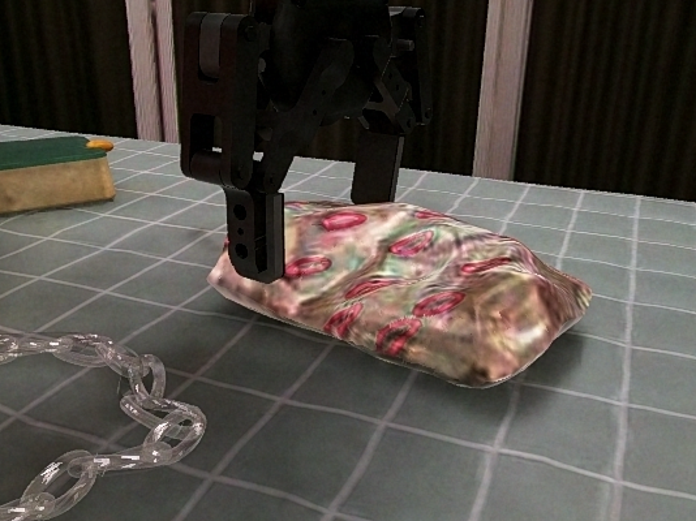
1. Depth check: which is nearer the camera, the clear plastic chain @ (42,502) or the shiny foil packet @ (454,332)?
(a) the clear plastic chain (b) the shiny foil packet
(a)
2. Which is the more distant of point (662,133) and point (628,291)?
(a) point (662,133) (b) point (628,291)
(a)
3. Say the depth of point (0,223).
(a) 171.5 centimetres (b) 22.1 centimetres (c) 43.8 centimetres (d) 86.6 centimetres
(c)
4. i need the depth for point (572,138)
(a) 45.0 centimetres (b) 78.6 centimetres
(b)
5. How far does the camera sit from point (597,116)?
(a) 75.8 centimetres (b) 44.5 centimetres
(a)
6. what depth is point (166,162) at
(a) 90.6 centimetres (b) 58.2 centimetres
(b)
7. distance camera point (385,366)
(a) 28.9 centimetres (b) 14.0 centimetres
(a)
